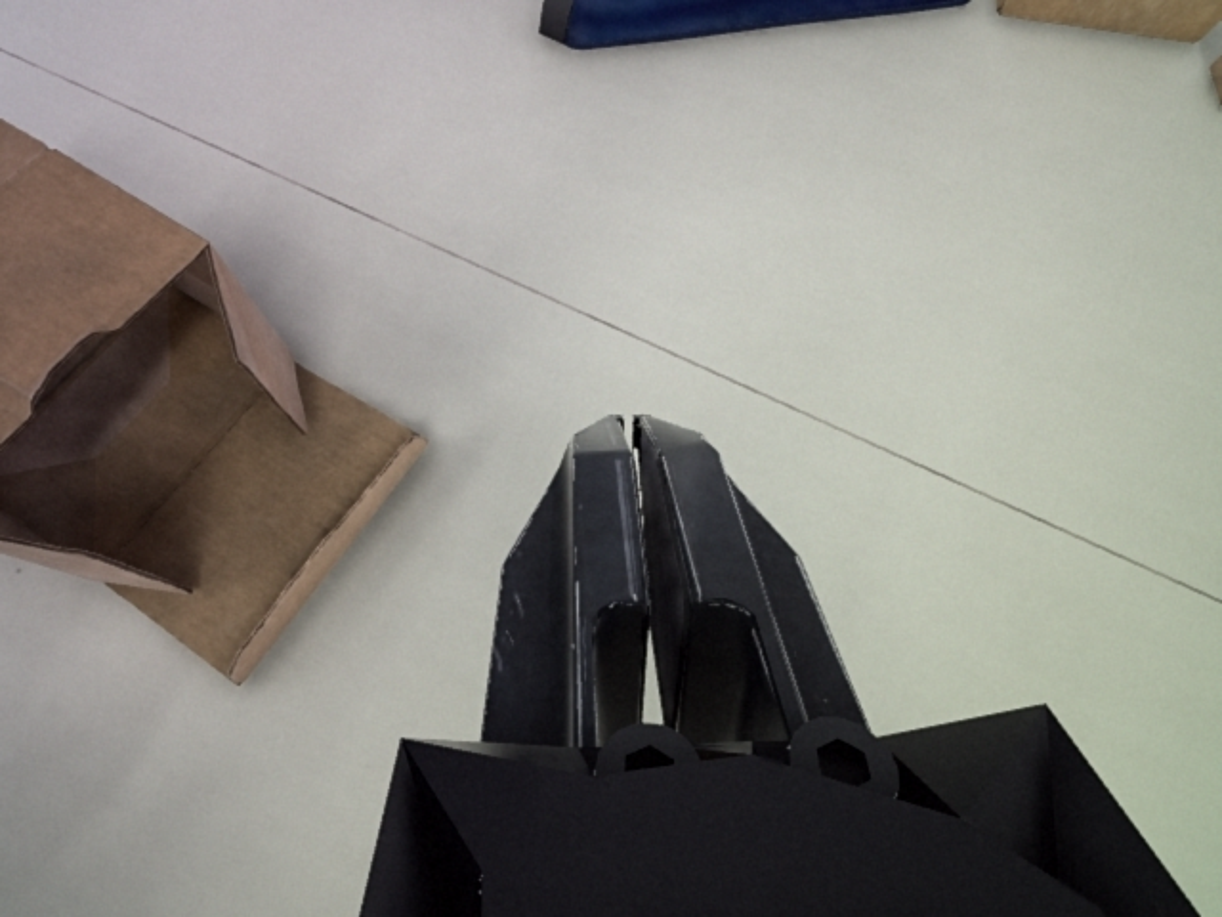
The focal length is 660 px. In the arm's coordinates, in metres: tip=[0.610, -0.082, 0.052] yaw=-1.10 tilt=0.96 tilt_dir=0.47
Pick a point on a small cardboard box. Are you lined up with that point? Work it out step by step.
Small cardboard box: pixel (105, 321)
Spot straight below the gripper: (605, 570)
Offset right in the image ≈ -0.139 m
Offset up in the image ≈ 0.060 m
Image right, in the arm's axes = (cos(yaw), sin(yaw)) = (cos(-1.10), sin(-1.10)) = (0.454, -0.891)
Image up, in the arm's axes = (-sin(yaw), cos(yaw)) = (0.891, 0.454)
Move = offset right × image right + offset up × image up = -0.139 × (0.454, -0.891) + 0.060 × (0.891, 0.454) = (-0.010, 0.151) m
Goal = tip + move = (0.610, -0.082) + (-0.010, 0.151) = (0.600, 0.069) m
Distance to move = √((-0.010)² + 0.151²) = 0.151 m
Lined up (within 0.02 m)? 0.151 ≥ 0.02, so no
